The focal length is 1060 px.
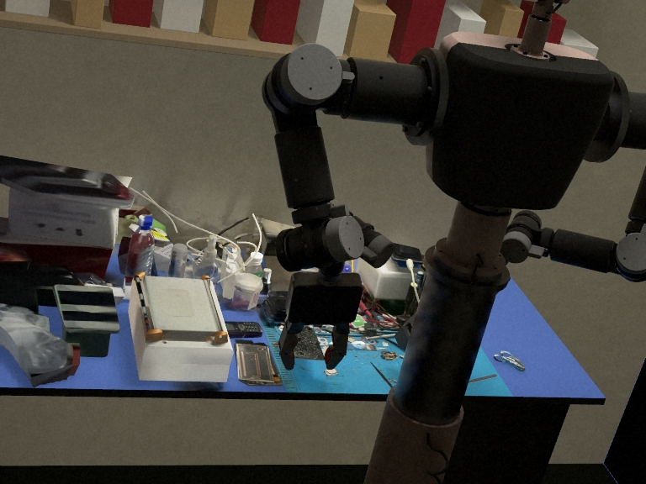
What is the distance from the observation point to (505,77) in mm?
1735

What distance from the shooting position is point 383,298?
266.6 cm

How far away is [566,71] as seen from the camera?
1767 mm

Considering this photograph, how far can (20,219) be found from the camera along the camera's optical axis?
242.9cm

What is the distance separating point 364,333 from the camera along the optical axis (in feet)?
8.498

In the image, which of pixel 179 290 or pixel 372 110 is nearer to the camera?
pixel 372 110

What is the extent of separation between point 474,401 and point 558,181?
29.87 inches

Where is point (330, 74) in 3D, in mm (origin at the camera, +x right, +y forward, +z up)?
(13, 1685, 266)

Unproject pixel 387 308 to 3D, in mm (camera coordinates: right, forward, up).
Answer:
(163, 2692, -169)

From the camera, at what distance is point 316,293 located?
214.5cm

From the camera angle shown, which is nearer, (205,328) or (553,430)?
(205,328)

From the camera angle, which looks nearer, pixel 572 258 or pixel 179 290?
pixel 572 258

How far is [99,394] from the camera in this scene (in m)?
2.189

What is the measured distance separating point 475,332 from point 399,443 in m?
0.288

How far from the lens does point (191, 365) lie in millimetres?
2228

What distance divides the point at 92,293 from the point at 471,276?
89.7cm

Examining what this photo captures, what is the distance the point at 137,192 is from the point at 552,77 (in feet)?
3.970
